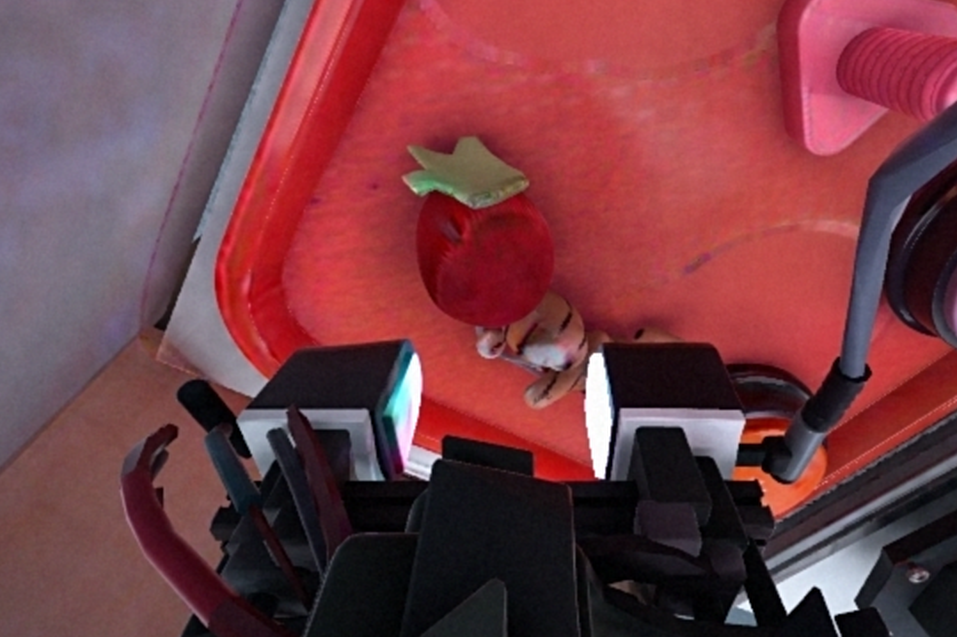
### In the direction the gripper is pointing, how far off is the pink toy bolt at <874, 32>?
Approximately 2.0 inches.

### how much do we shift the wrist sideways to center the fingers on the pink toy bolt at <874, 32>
3.9 inches to the right.

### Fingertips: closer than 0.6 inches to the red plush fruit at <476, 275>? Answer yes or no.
No.

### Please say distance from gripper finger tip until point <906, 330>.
Approximately 7.7 inches.

